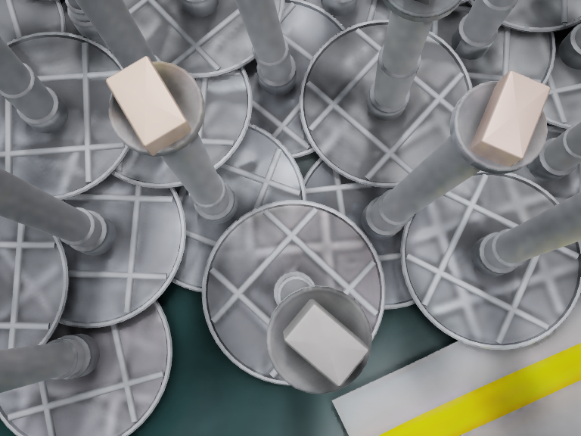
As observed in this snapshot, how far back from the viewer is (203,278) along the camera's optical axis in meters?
0.282

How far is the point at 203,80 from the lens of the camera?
0.299 metres

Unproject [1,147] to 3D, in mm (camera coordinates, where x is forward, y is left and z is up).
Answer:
(287, 154, 37)

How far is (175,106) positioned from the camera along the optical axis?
0.489ft

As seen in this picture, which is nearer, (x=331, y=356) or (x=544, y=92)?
(x=331, y=356)

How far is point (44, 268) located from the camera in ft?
0.917

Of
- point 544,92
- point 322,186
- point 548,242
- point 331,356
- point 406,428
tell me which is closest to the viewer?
point 331,356

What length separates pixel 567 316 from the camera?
10.96 inches

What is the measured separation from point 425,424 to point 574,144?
0.157 m

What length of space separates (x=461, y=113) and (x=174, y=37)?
0.646 ft

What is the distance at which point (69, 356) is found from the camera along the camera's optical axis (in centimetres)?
24.8

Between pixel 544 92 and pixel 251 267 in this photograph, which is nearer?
pixel 544 92

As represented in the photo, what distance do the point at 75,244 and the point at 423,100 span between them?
198mm

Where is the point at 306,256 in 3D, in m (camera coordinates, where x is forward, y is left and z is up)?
(0.286, -0.009, -0.021)

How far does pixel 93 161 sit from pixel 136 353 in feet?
0.341

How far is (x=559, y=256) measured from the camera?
0.940ft

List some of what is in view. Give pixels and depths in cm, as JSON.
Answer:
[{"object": "gray stand", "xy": [259, 286], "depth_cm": 28.4}, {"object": "long yellow tape strip", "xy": [529, 386], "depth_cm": 27.6}]

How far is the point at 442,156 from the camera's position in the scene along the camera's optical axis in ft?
0.603
